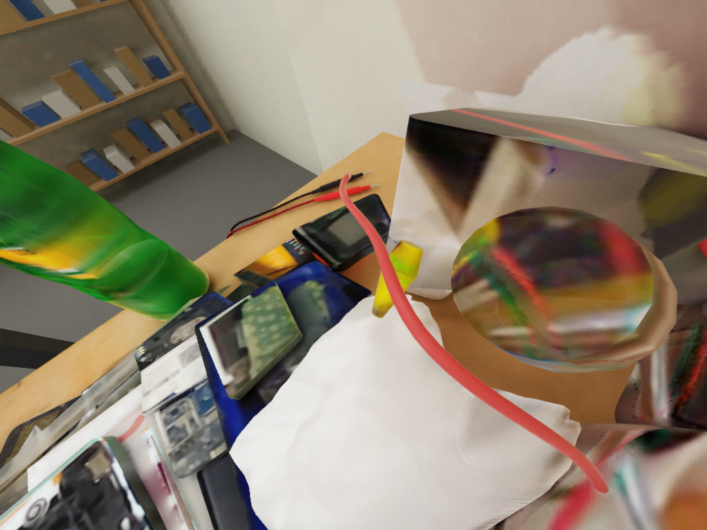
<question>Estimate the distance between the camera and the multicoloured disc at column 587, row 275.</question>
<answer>About 59 mm.</answer>
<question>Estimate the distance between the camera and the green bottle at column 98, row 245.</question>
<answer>About 150 mm.</answer>
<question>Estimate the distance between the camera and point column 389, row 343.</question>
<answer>About 135 mm.</answer>
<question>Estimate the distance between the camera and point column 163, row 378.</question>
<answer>About 161 mm.</answer>
